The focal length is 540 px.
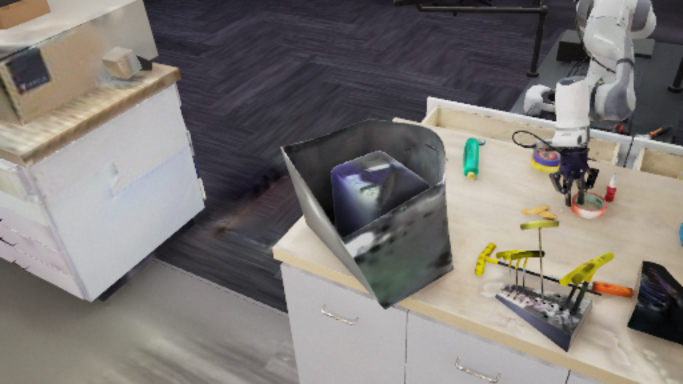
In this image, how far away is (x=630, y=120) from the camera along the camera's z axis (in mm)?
2119

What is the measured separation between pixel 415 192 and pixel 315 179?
303 millimetres

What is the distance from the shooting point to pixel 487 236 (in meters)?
1.48

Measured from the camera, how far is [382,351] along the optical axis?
1489 millimetres

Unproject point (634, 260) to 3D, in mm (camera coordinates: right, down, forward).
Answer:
(745, 175, 1380)

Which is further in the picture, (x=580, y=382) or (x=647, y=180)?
(x=647, y=180)

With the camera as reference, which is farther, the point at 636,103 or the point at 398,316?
the point at 636,103

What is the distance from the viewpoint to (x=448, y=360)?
1.36 meters

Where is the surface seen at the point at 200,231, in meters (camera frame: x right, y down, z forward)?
(-0.761, 0.213, 2.932)

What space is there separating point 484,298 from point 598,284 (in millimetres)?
268

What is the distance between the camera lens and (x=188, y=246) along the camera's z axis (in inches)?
111.85

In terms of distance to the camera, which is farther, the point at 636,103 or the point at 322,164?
the point at 636,103

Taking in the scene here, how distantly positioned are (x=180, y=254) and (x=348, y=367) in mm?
1463

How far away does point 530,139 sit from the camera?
2105 millimetres

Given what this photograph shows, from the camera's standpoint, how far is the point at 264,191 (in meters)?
3.20

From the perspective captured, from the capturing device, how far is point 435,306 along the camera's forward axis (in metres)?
1.29

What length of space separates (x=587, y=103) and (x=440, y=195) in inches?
22.51
